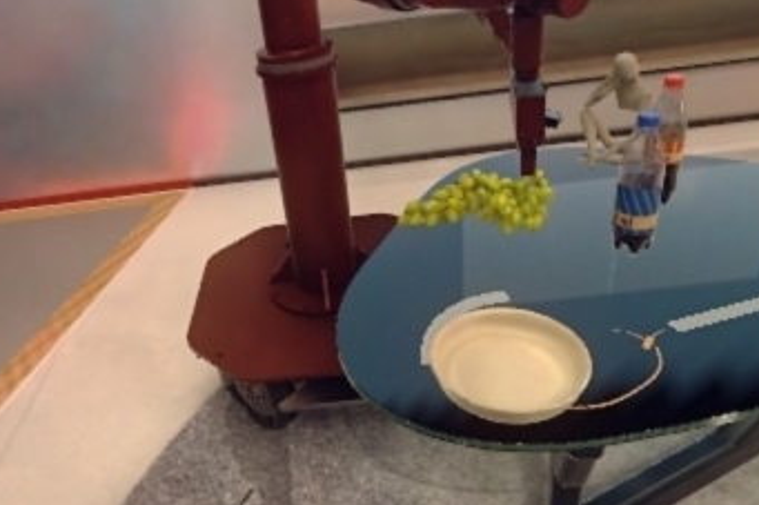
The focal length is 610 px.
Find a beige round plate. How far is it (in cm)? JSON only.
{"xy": [484, 350], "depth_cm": 83.9}
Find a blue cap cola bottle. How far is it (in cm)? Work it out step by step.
Location: (651, 172)
Endpoints: (630, 253), (647, 129)
Span in pixels = sqrt((647 - 630)**2 + (253 - 129)**2) = 125 px
Actual span ~ 20.4 cm
Depth = focal length * actual span / span in pixels = 610 * 20.4 / 125 = 99.6 cm
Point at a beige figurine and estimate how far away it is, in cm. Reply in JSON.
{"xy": [626, 74], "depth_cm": 120.8}
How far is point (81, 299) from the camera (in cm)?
180.7
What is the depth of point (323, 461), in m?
1.182
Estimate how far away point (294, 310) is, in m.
1.208
